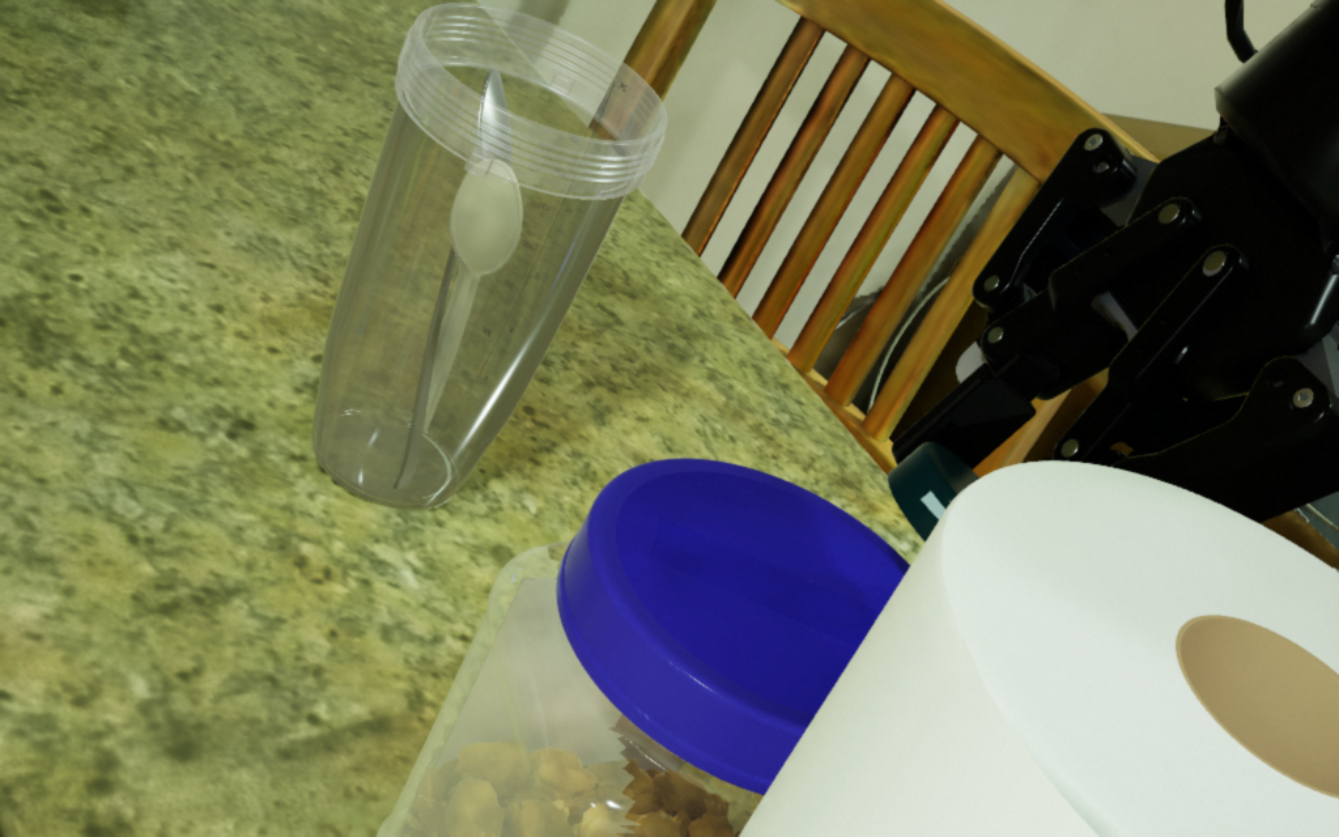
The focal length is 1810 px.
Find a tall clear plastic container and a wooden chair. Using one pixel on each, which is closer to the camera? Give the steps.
Tall clear plastic container: pixel (399, 377), depth ≈ 69.7 cm
Wooden chair: pixel (964, 73), depth ≈ 140.5 cm
Depths: 69.7 < 140.5
Closer to the camera: tall clear plastic container
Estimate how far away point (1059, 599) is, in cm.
32.7
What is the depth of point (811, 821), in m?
0.338
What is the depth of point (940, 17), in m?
1.411
